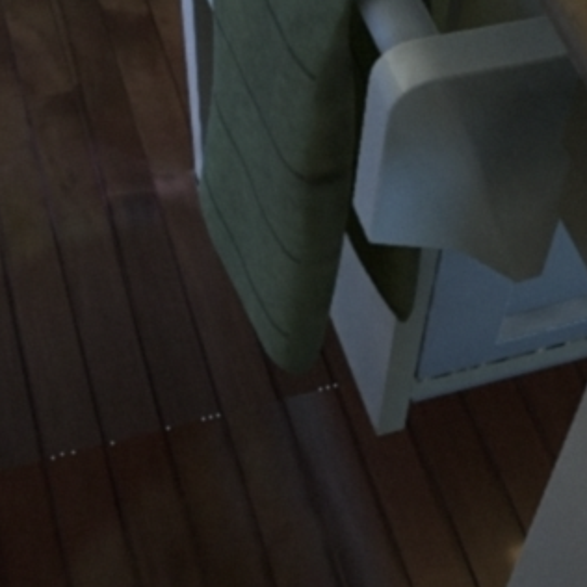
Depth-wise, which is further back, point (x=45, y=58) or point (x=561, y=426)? Between point (x=45, y=58) and point (x=561, y=426), the one lying at greater depth is point (x=45, y=58).
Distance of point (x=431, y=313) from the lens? Looking through the camera, point (x=431, y=313) is about 0.80 metres away.
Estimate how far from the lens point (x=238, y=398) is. Judging by eye, point (x=238, y=398) is 1.35 metres from the camera.
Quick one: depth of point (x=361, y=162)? The camera is separated from point (x=361, y=162) by 0.50 metres.
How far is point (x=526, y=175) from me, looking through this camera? Point (x=526, y=175) sits 0.51 metres from the camera.
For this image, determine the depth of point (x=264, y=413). Point (x=264, y=413) has a depth from the camera of 1.34 metres.
